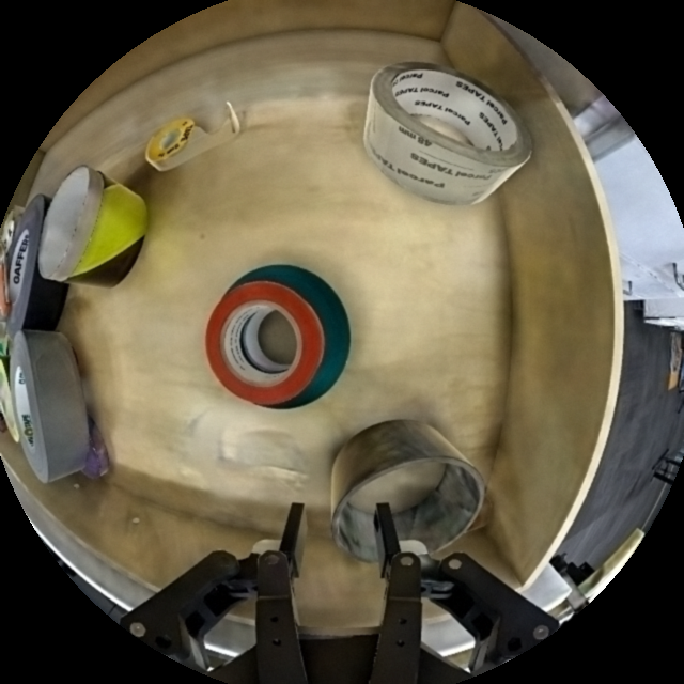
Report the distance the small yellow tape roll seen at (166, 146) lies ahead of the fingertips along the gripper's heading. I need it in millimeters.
21 mm
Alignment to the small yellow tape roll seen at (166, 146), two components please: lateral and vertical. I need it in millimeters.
142 mm left; 254 mm up
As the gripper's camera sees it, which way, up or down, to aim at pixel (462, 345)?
up
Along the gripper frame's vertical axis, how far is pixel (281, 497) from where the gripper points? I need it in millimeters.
14 mm down
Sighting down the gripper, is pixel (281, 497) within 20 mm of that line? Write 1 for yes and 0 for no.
0
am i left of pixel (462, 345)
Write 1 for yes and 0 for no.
1
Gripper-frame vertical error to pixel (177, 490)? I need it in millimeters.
26 mm down
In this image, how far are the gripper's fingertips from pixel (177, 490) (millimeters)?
137 mm
